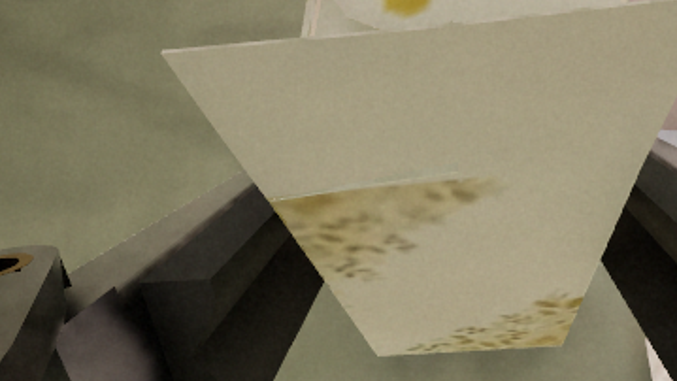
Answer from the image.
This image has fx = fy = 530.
**Tell me if the white gift box at (506, 165) is beyond 4 inches from the camera.**
no

**How far is the surface at (319, 176) from me, looking through this camera? Tell me briefly.**
Estimated at 2.7 inches.

**Could you estimate how far the surface at (570, 223) is from the camera? Tell me briefly.**
The camera is 3.1 inches from the surface at (570, 223).

**closer to camera: the surface at (500, 291) or the surface at (506, 125)? Tell me briefly.**
The surface at (506, 125) is nearer the lens.

**Work out how far the surface at (470, 6) is from the camera's viewpoint. Tell me briefly.**
The depth is 3.0 inches.

**Need depth of the surface at (615, 117) from the camera. Tell me briefly.**
The depth is 2.3 inches.

**need distance the surface at (570, 223) to the surface at (470, 6)
Tell me briefly.**
Estimated: 1.4 inches.

